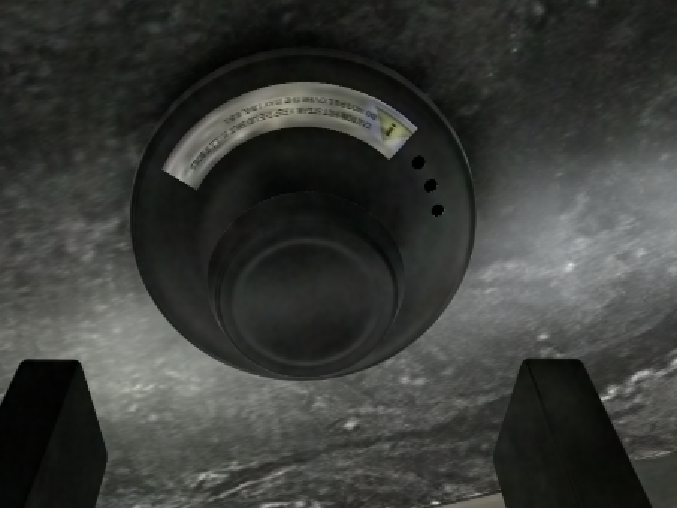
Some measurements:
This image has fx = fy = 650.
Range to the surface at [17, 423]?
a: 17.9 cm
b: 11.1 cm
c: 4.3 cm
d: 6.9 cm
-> d
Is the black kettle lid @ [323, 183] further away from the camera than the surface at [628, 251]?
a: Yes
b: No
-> b
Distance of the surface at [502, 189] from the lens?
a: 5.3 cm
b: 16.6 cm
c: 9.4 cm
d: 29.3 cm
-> b
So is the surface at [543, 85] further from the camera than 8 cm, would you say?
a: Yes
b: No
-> a
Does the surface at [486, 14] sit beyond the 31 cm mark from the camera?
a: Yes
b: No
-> b
